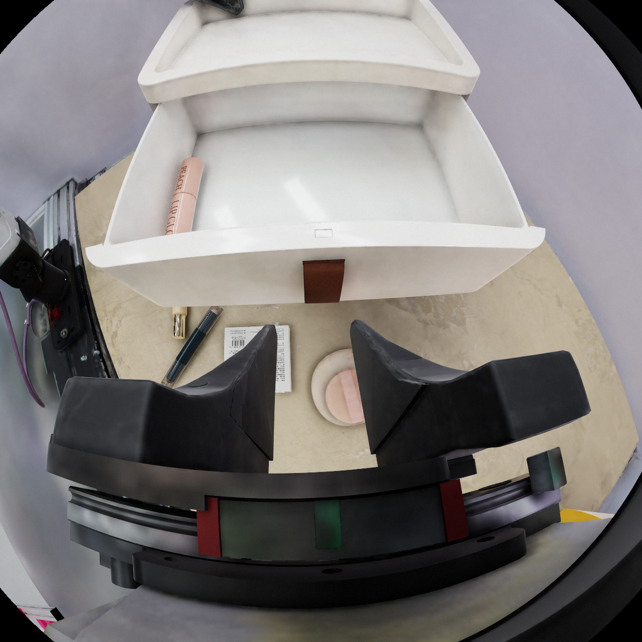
Q: Does the ray from the fingers go within 4 cm of the peach lip gloss near x=182, y=207?
A: No
Q: how far is the black makeup pen near x=196, y=342 in front of gripper along the direction its pointing
[centimeters] Answer in a sentence.
A: The forward distance from the fingertips along the tool axis to the black makeup pen near x=196, y=342 is 8.6 cm.
Q: Where's the black makeup pen near x=196, y=342 relative to the claw, left or right? Answer in a sentence.
A: With respect to the fingers, the black makeup pen near x=196, y=342 is located on the left.
Q: Would the gripper still be short of the peach lip gloss near x=182, y=207 after advancing 5 cm in the direction it points?
A: Yes
